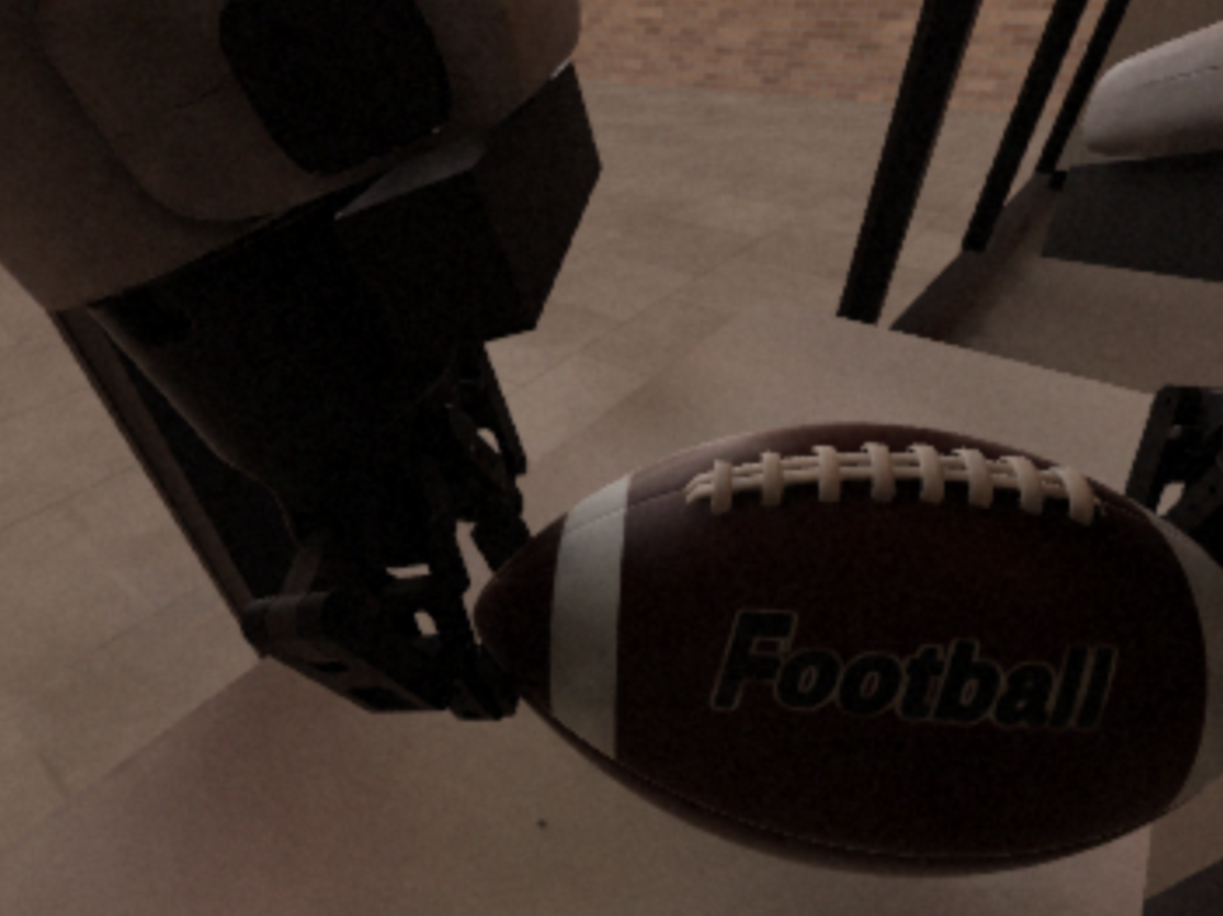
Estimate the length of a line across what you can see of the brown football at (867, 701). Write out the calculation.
Actual span ~ 12.9 cm
Opposite edges: (825, 870), (935, 429)
Span in pixels = sqrt((935 - 825)**2 + (870 - 429)**2) = 455 px
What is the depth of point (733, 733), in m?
0.16
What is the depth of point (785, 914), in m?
0.26
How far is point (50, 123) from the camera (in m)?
0.10
